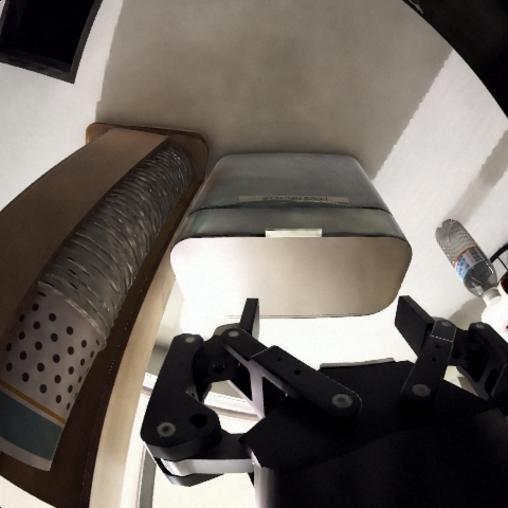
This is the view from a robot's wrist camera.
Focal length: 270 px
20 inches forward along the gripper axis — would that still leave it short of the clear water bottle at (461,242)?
No
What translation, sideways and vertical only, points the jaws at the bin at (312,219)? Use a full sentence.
To face the bin at (312,219) head-on, the hand should translate 0.0 inches to the left and 1.6 inches up.
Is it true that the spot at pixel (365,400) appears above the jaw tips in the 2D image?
No.
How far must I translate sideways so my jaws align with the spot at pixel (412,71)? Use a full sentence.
The left/right displacement of the spot at pixel (412,71) relative to the tool tip is 6.4 inches to the right.
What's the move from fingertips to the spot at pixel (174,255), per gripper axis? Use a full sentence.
Reaching the spot at pixel (174,255) means the fingers travel 5.1 inches to the left, 0.5 inches up and 2.9 inches forward.
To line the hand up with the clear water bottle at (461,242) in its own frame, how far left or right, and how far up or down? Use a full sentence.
The alignment correction needed for the clear water bottle at (461,242) in gripper coordinates is 11.7 inches to the right and 0.7 inches down.
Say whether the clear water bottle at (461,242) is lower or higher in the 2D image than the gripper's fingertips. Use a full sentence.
The clear water bottle at (461,242) is higher in the 2D image.
